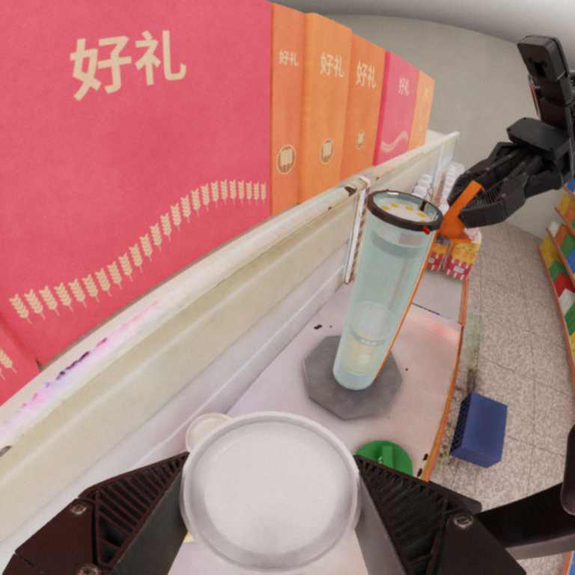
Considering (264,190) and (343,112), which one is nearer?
(264,190)

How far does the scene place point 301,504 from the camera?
0.07m

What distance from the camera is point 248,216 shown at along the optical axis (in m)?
0.40

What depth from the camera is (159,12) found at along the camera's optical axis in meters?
0.15

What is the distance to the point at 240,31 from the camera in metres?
0.23

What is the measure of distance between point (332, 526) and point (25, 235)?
279 mm

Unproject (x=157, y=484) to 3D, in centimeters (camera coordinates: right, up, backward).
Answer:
(-4.2, -6.4, -7.0)

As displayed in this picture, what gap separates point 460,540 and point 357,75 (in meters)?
0.65

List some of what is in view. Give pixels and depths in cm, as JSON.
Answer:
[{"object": "transparent cylinder", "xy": [340, 378], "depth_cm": 41.0}, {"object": "white round container", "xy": [279, 463], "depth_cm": 8.6}, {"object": "orange cardboard box", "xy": [284, 197], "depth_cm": 44.9}]

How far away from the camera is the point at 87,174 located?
0.19 meters

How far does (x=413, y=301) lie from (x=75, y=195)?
24.54 inches

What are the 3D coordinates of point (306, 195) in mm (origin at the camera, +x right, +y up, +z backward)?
(33, 160, -474)

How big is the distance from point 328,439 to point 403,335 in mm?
473

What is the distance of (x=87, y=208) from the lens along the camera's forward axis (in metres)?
0.20

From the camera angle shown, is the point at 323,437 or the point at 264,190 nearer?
the point at 323,437

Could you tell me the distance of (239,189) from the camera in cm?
36.0

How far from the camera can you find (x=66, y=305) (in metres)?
0.22

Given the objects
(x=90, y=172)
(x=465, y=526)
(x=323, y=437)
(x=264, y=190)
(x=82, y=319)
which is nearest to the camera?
(x=465, y=526)
